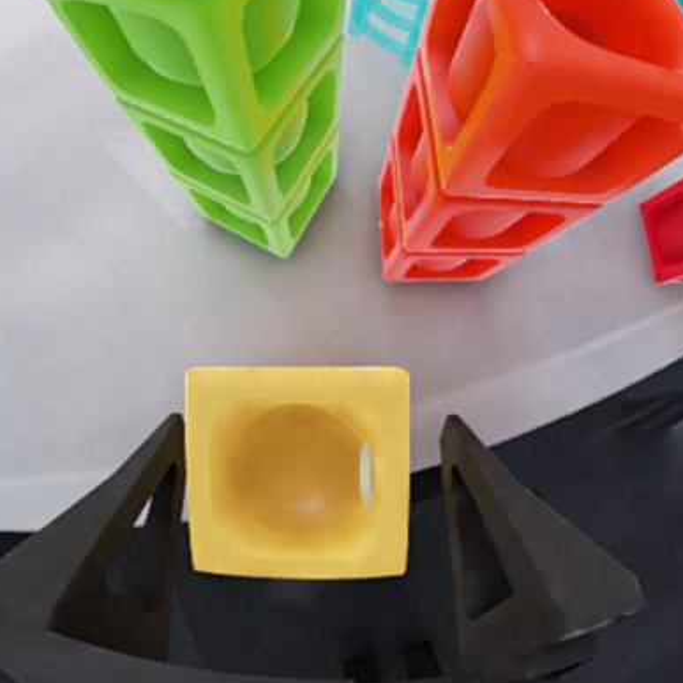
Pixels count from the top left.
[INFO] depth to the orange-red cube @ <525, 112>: 0.05m.
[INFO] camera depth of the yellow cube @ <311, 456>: 0.09m.
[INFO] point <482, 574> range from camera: 0.11m.
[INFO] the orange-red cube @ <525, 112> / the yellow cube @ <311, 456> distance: 0.08m.
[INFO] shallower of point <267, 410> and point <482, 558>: Point <267, 410>.
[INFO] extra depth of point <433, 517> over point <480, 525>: 0.48m.
